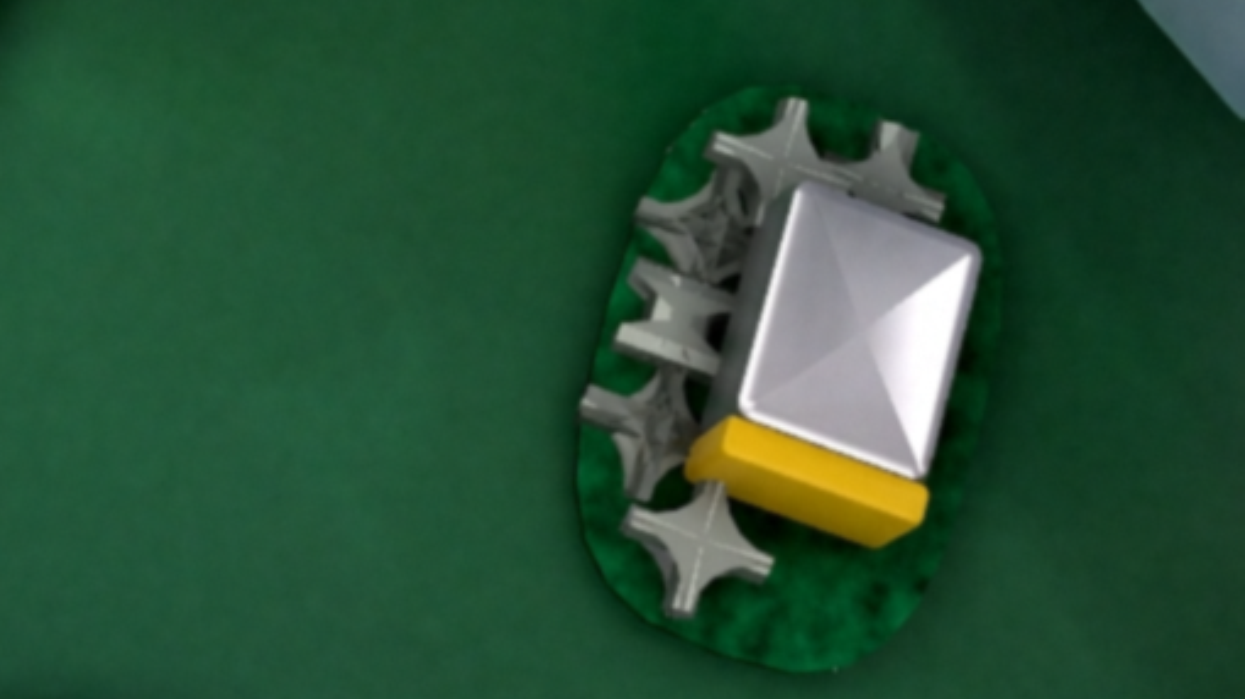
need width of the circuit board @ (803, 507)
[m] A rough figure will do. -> 0.04
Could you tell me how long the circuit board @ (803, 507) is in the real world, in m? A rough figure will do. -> 0.05
